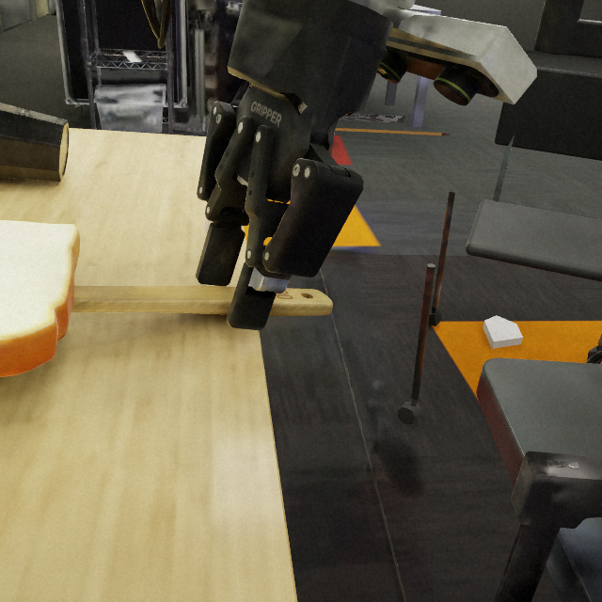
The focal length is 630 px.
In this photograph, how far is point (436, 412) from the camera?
159.6 centimetres

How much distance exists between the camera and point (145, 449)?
10.53 inches

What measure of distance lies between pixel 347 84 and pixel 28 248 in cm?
17.8

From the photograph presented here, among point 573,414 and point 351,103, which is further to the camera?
point 573,414

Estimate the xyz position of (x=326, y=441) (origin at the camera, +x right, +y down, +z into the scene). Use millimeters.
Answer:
(61, 329, 1465)

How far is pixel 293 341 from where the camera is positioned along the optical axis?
1.839 m

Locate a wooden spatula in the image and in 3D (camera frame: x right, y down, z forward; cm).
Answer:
(118, 298), at (-9.7, -0.1, 33.3)

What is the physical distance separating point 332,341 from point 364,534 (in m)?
0.711

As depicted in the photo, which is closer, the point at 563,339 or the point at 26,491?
the point at 26,491

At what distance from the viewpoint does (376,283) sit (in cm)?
222.6

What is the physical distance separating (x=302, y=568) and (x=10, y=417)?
0.989m

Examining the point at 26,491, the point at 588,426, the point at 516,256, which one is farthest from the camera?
the point at 516,256

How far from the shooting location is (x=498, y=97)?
324 millimetres

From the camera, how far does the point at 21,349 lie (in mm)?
248

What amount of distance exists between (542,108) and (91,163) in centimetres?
130.1

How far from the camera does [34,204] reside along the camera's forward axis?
1.645 feet

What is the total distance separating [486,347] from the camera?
6.226 feet

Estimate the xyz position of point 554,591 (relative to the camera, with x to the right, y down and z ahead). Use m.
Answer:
(0.467, 0.534, 1.152)
